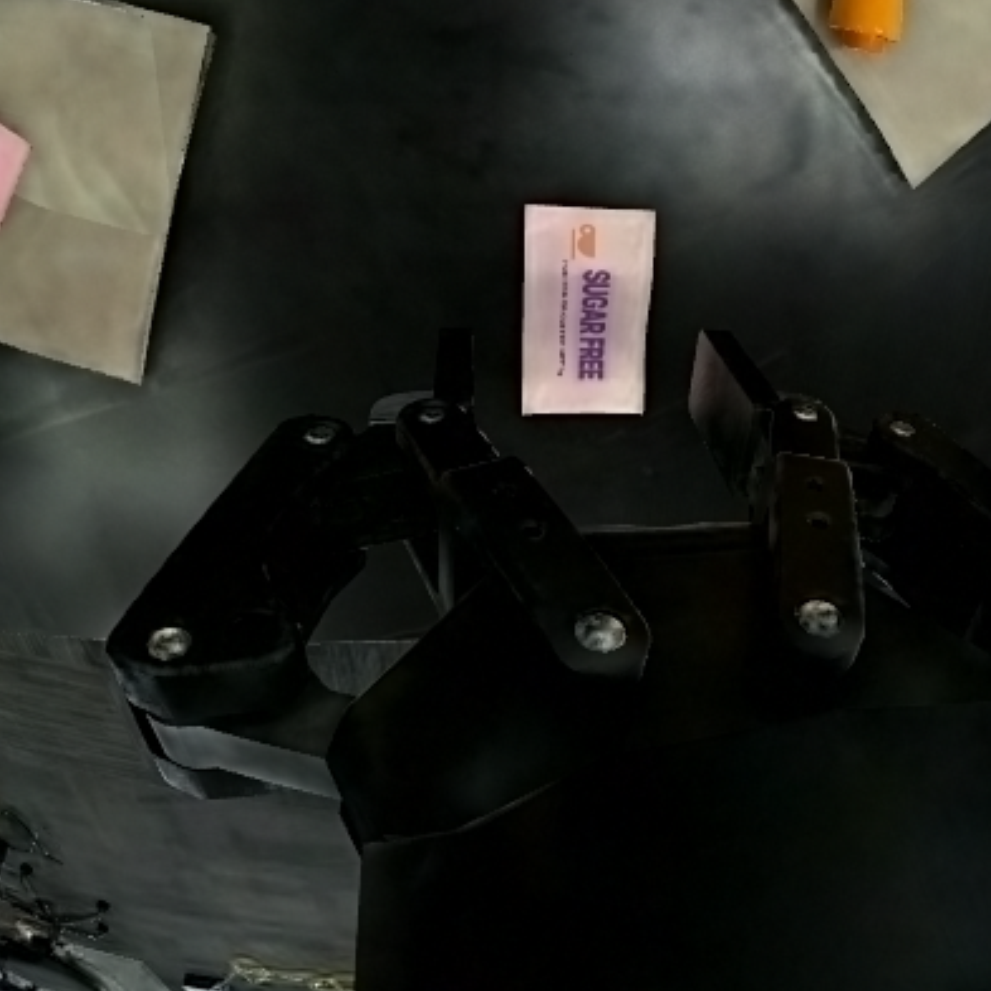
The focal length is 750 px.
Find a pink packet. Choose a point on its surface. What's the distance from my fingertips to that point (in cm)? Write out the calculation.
Where the fingertips would meet: pixel (581, 361), depth ≈ 17.3 cm
Pink packet: pixel (608, 278), depth ≈ 19.8 cm
Ahead = object depth - fingertip depth = 19.8 - 17.3 = 2.5 cm
Right of the fingertips ≈ 1.1 cm
Down from the fingertips ≈ -2.3 cm
Distance = √(ahead² + right² + down²) = √(2.5² + 1.1² + (-2.3)²) = 3.6 cm
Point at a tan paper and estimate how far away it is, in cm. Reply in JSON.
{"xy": [79, 263], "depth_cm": 19.4}
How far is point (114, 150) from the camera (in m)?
0.181
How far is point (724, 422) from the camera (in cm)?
14.8
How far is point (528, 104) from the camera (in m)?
0.180
